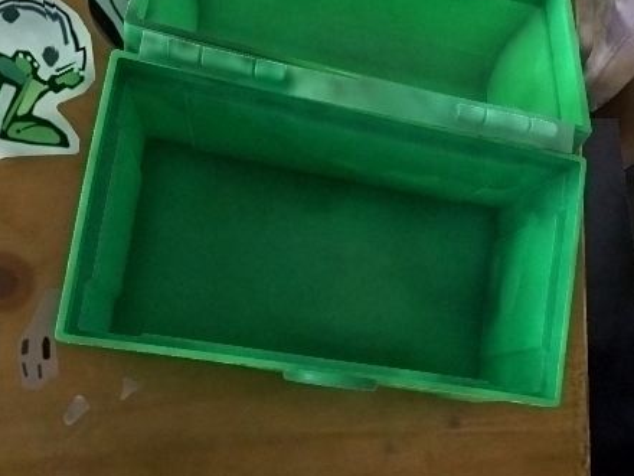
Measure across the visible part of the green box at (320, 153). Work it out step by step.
Actual size ≈ 14.2 cm
Edge pixels: (95, 127), (584, 184)
Size in the image = sqrt((584 - 95)^2 + (184 - 127)^2) = 492 px
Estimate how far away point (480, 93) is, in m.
0.291
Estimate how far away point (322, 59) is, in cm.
27.4
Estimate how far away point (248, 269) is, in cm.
26.0
